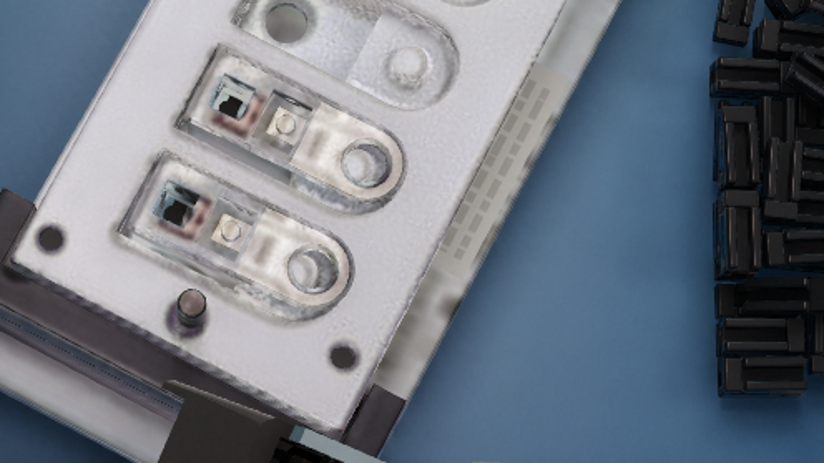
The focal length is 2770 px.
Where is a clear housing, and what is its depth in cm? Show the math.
Position in the image: (211, 228)
Endpoints: (142, 193), (347, 293)
Apparent size = √((347 - 142)² + (293 - 193)²) = 228 px
Real size ≈ 4.6 cm
Distance = focal length · real size / apparent size = 2770 · 4.6 / 228 = 55.9 cm
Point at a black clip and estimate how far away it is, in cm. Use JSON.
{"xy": [725, 30], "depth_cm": 62.9}
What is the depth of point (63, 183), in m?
0.564
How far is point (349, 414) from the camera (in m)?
0.556
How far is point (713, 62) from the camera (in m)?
0.626
